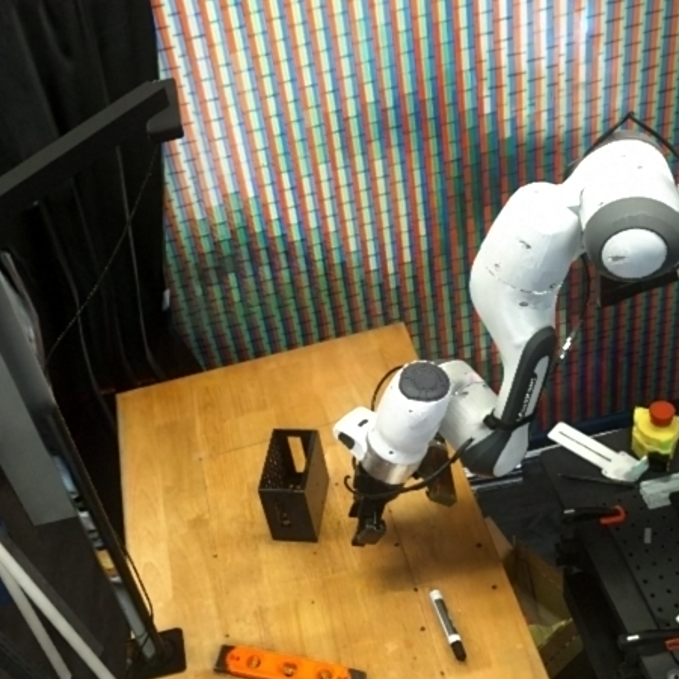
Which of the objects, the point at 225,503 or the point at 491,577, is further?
the point at 225,503

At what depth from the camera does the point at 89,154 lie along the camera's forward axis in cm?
109.8

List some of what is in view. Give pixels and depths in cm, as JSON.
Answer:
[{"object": "white bracket", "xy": [625, 473], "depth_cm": 169.7}, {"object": "emergency stop button", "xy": [658, 432], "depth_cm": 170.5}, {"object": "black box", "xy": [311, 500], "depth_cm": 164.6}]

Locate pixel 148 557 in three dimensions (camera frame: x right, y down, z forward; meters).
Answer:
(-0.324, 0.371, 1.716)

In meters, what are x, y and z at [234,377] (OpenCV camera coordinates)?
(-0.208, 0.076, 2.005)

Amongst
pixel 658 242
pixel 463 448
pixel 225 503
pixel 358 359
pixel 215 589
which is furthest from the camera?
pixel 358 359

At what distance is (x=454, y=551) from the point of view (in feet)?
5.39

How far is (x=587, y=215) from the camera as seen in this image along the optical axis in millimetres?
1175

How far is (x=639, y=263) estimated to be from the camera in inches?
44.74

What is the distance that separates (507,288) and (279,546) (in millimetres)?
673

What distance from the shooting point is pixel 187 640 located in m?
1.59

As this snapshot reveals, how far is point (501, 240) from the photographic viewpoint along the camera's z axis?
1.24 metres

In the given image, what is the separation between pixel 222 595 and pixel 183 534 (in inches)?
5.85

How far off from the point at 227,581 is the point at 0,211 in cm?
83.6

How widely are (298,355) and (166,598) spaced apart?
1.894 ft

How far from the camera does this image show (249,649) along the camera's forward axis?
5.065ft

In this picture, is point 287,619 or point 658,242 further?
point 287,619

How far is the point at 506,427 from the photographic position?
1352 mm
